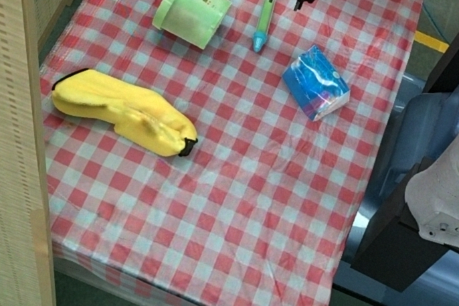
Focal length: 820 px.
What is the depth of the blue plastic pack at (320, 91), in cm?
177.9
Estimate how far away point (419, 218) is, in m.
1.70
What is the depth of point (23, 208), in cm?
135.4
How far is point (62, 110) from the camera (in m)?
1.63
